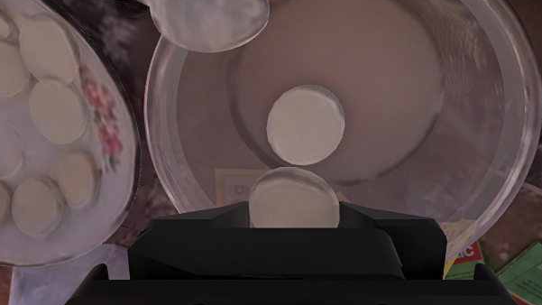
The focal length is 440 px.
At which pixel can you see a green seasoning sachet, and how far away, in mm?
(531, 276), 338 mm

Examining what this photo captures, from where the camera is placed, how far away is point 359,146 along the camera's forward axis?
27.1cm

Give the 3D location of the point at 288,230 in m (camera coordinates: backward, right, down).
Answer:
(-0.120, 0.005, 0.021)

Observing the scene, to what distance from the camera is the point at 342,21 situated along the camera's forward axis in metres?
0.237

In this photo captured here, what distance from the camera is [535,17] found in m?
0.244

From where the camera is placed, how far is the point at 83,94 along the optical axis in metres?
0.296

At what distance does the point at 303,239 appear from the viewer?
0.385ft

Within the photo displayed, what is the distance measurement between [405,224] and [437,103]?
0.152 meters

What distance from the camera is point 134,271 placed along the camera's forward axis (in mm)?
117

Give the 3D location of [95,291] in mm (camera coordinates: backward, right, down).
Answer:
(-99, -39, 31)

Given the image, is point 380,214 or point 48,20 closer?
point 380,214

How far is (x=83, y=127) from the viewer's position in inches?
11.99

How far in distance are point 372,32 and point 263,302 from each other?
18.2cm

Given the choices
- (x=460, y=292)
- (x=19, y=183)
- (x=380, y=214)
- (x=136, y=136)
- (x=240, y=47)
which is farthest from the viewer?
(x=19, y=183)

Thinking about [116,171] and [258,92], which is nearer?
[258,92]

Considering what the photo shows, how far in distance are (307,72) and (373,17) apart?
0.157 ft

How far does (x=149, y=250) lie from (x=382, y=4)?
0.181 m

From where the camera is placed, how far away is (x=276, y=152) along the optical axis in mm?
273
